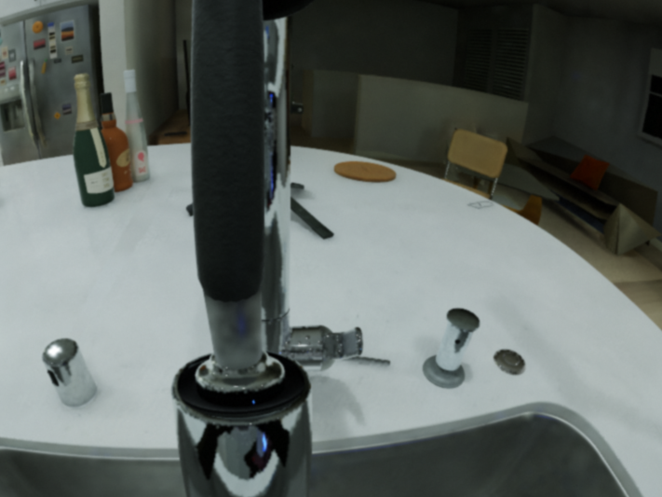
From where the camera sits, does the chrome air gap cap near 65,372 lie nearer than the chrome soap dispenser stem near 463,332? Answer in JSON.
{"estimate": true}
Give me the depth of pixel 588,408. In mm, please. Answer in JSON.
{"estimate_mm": 376}
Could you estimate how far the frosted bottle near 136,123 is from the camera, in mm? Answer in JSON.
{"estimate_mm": 873}
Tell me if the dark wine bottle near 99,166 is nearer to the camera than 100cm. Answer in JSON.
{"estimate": true}
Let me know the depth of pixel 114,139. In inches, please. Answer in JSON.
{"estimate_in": 31.8}
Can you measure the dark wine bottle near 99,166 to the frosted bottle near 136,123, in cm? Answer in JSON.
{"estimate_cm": 18.7}
